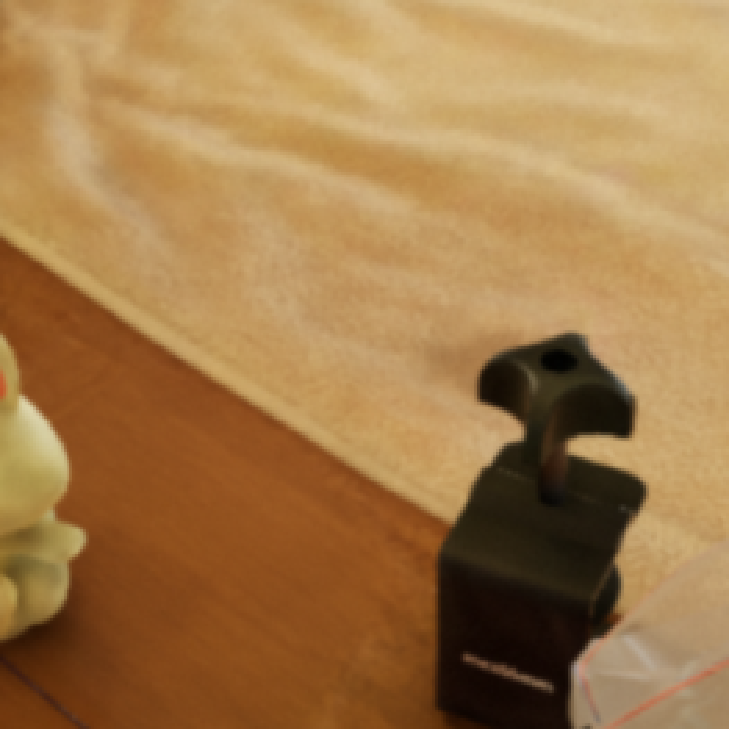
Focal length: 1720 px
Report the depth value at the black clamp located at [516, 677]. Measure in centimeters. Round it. 51
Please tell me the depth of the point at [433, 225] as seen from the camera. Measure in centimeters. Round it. 72
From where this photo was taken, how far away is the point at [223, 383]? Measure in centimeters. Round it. 66
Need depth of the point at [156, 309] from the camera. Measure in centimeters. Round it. 69
